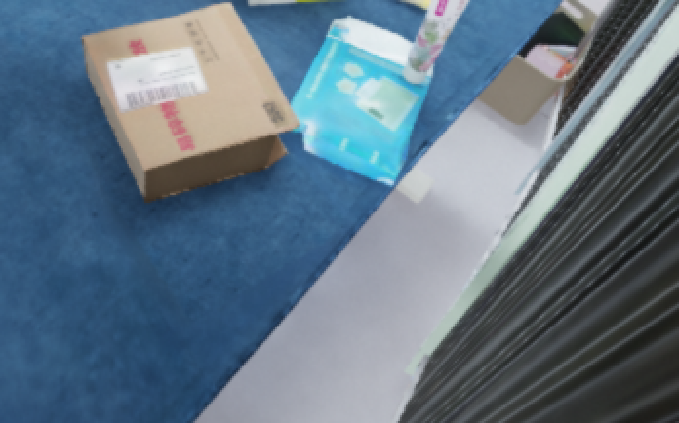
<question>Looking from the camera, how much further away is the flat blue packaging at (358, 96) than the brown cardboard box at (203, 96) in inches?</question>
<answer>5.5 inches.</answer>
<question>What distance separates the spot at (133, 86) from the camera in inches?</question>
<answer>31.8 inches.</answer>
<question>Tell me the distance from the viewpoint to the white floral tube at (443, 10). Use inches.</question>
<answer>34.3 inches.</answer>
